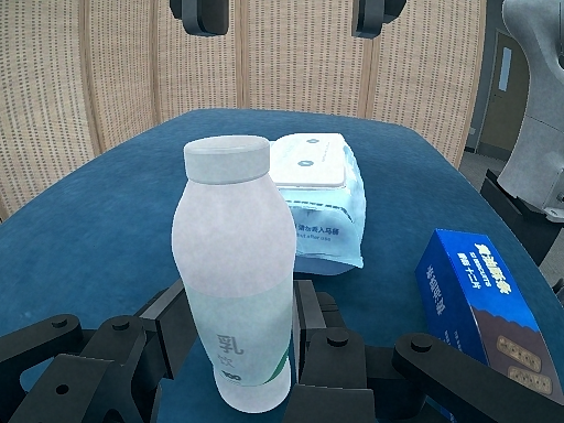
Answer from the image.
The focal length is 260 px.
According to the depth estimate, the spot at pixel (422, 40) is 766 mm from the camera.
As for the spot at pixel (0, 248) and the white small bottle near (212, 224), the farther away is the spot at pixel (0, 248).
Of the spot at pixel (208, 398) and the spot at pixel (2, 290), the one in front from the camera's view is the spot at pixel (208, 398).
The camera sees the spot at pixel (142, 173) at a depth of 351 mm.
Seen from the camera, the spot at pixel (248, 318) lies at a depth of 66 mm.
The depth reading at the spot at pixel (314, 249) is 162 mm.
